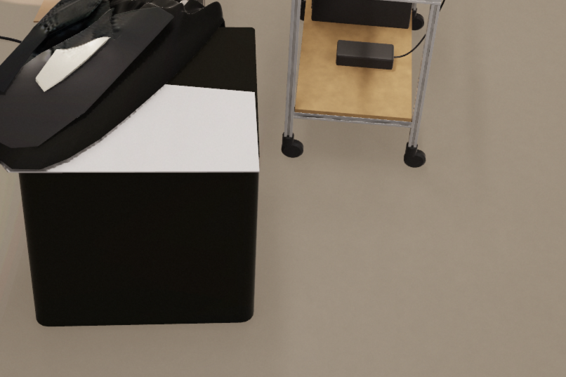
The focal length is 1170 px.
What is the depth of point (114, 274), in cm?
236.1
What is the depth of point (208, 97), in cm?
229.6
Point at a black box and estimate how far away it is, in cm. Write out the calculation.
Pixel: (98, 236)
Edges: (19, 179), (259, 174)
Size in pixels = sqrt((259 - 19)^2 + (179 - 174)^2) = 240 px
Actual size ≈ 43.7 cm
Distance from the camera = focal length * actual size / size in pixels = 1170 * 43.7 / 240 = 213.0 cm
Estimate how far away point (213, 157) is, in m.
2.182
